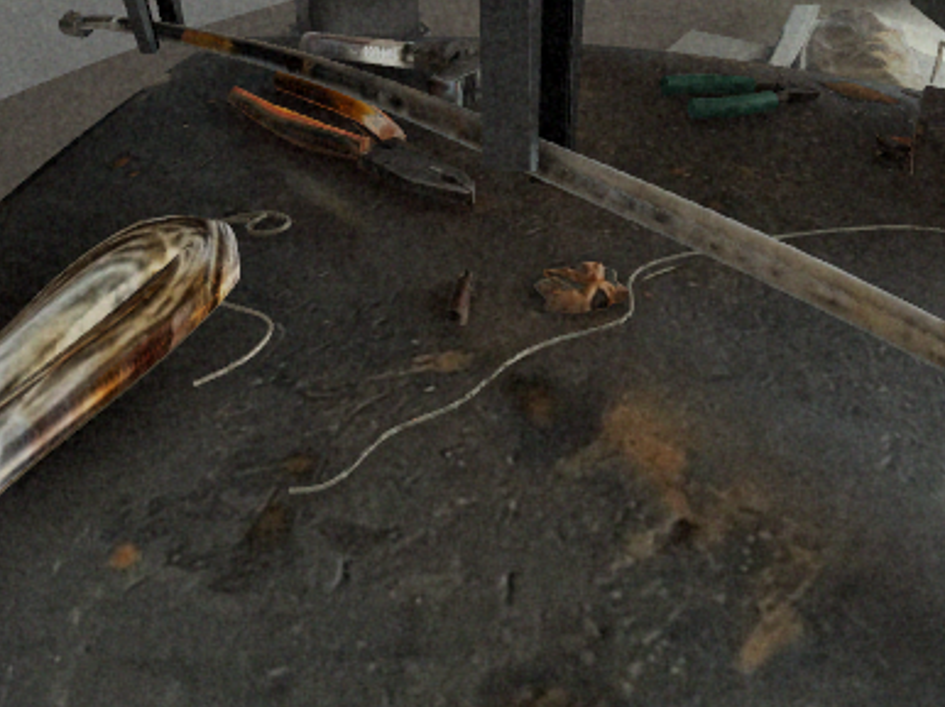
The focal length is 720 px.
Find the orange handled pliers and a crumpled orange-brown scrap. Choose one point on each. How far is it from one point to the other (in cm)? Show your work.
Orange handled pliers: pixel (373, 160), depth ≈ 36.4 cm
Crumpled orange-brown scrap: pixel (574, 297), depth ≈ 28.6 cm
Difference in the image plane ≈ 12.5 cm
Depth difference = 36.4 - 28.6 = 7.8 cm
Straight-line distance = sqrt(difference in the image plane^2 + depth difference^2) = sqrt(12.5^2 + 7.8^2) = 14.7 cm
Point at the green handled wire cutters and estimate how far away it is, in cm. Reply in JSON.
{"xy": [777, 94], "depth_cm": 45.9}
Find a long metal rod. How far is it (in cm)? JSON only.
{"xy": [882, 316], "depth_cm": 19.9}
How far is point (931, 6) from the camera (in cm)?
50.5
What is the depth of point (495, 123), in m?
0.253
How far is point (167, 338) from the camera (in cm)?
22.4
